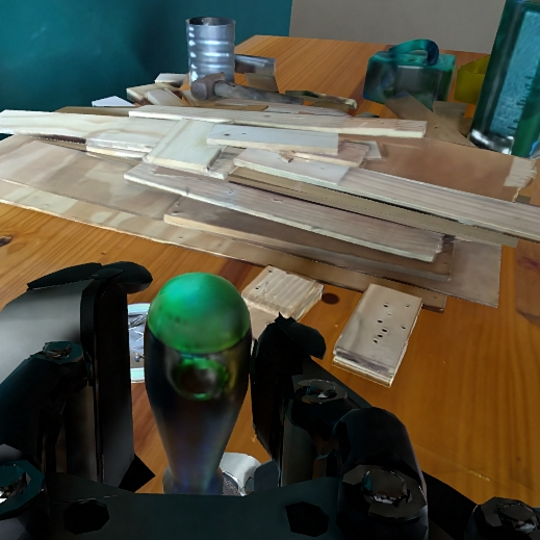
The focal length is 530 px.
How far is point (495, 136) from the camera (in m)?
0.806
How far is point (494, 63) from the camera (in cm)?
77.3
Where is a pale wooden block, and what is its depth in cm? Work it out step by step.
Position in the image: (394, 323)
Opposite edges: (351, 315), (408, 338)
Apparent span = sqrt((408 - 351)^2 + (338 - 315)^2) = 61 px
Real span: about 5.1 cm
Distance = focal length * real span / apparent span = 530 * 5.1 / 61 = 44.3 cm
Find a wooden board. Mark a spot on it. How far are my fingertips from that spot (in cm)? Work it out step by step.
Where the fingertips would meet: pixel (197, 350), depth: about 14.7 cm
Wooden board: pixel (360, 226), depth: about 61.3 cm
Ahead = object depth - fingertip depth = 61.3 - 14.7 = 46.6 cm
Right of the fingertips: about 18.9 cm
Down from the fingertips: about -5.5 cm
Distance = sqrt(ahead^2 + right^2 + down^2) = sqrt(46.6^2 + 18.9^2 + (-5.5)^2) = 50.6 cm
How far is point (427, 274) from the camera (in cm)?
55.4
